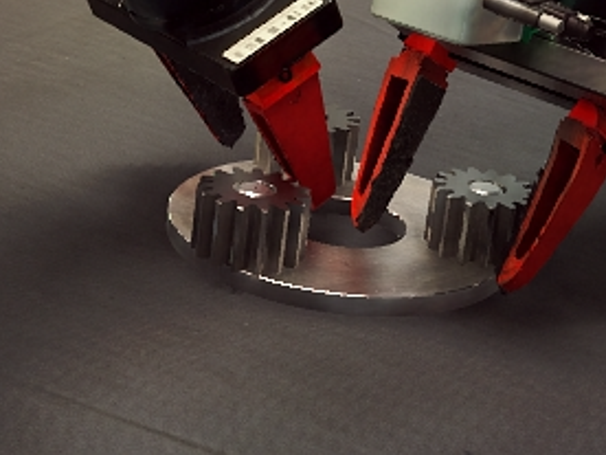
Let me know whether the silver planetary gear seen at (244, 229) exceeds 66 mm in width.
no
